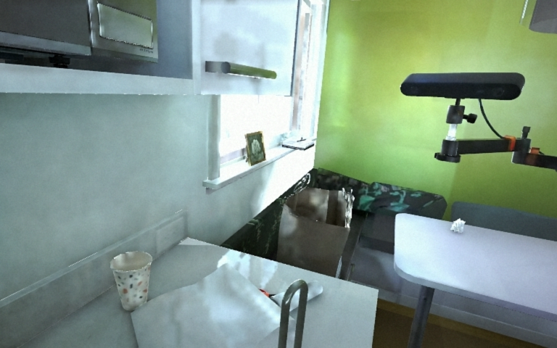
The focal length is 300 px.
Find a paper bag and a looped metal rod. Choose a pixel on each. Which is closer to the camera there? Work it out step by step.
Paper bag: pixel (320, 226), depth ≈ 96.7 cm
Looped metal rod: pixel (301, 314), depth ≈ 34.6 cm
Comparison: 34.6 < 96.7
Closer: looped metal rod
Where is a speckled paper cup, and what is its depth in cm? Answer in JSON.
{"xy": [132, 286], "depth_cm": 67.6}
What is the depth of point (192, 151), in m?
1.042
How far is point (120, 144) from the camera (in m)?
0.758
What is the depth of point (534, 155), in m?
0.638
